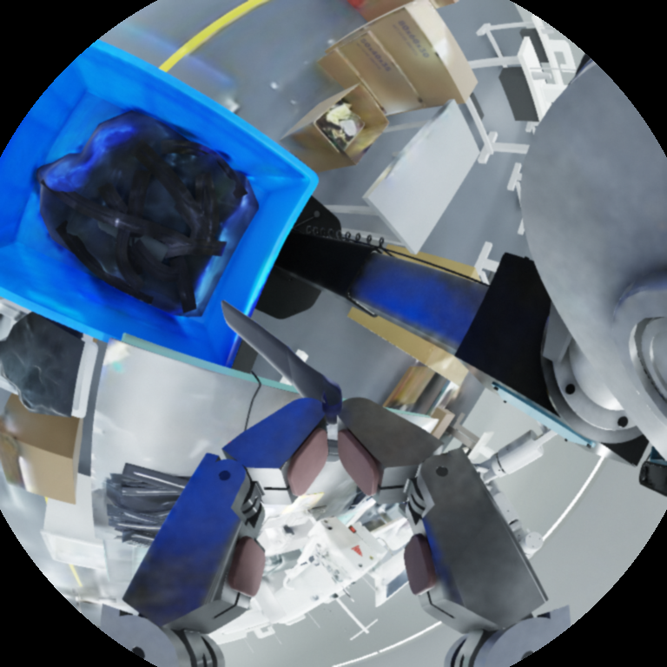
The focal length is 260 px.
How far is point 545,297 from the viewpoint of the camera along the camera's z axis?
242mm

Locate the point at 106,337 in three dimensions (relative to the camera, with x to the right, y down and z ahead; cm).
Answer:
(-33.7, 0.6, 28.2)

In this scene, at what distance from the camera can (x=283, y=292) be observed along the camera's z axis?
3.528 ft

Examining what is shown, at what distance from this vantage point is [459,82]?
0.721 meters

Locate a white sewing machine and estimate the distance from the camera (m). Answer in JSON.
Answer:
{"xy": [335, 548], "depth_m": 0.507}

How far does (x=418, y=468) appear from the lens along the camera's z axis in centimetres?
9.2

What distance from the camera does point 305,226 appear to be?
1.004 m

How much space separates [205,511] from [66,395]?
689 millimetres

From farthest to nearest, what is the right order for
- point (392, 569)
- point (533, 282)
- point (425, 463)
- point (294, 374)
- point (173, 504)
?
point (392, 569) → point (173, 504) → point (533, 282) → point (294, 374) → point (425, 463)

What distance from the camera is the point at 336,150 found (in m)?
0.893

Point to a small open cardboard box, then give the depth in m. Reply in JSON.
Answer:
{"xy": [328, 129], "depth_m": 0.881}

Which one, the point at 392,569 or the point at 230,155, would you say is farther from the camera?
the point at 392,569

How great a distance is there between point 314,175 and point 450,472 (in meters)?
0.447

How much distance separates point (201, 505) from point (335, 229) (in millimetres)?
1149

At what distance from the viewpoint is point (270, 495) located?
0.333ft

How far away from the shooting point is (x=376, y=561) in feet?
1.657

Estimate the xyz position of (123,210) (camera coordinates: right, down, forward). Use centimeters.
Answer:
(-35.7, -20.9, 30.5)

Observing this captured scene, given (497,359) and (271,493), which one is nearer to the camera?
(271,493)
